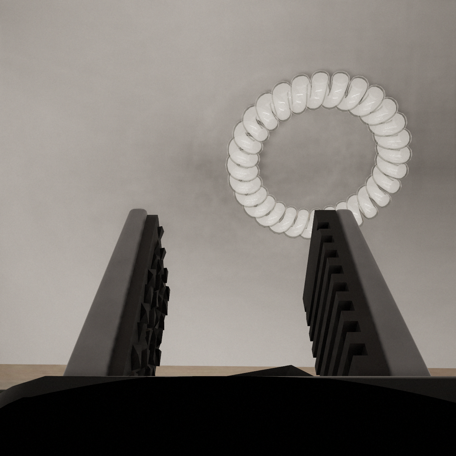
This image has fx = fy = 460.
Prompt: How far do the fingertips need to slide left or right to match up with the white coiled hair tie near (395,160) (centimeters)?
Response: 4.2 cm to the right

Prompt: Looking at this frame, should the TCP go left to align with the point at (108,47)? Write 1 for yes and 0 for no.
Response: 1

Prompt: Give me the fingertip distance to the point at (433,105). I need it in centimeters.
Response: 7.3 cm

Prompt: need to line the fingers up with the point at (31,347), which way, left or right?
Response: left

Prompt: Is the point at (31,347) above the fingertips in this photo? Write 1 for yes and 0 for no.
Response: 0

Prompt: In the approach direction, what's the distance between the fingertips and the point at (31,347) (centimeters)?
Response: 4.7 cm

